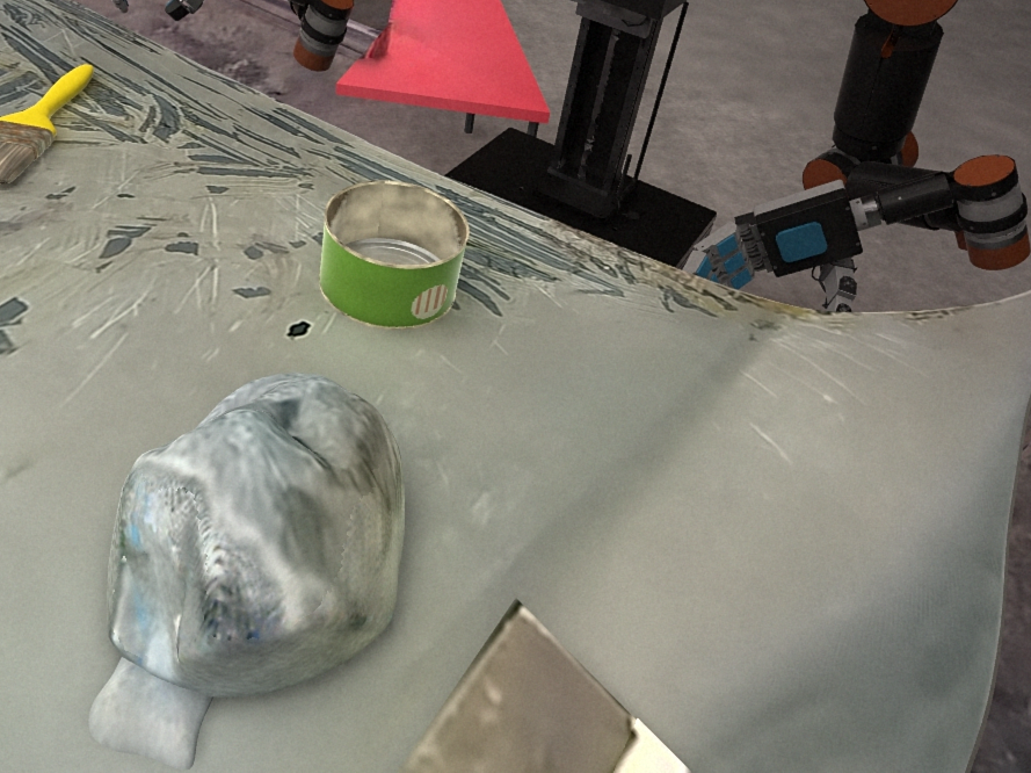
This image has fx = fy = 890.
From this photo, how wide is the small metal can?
Around 9.6 cm.
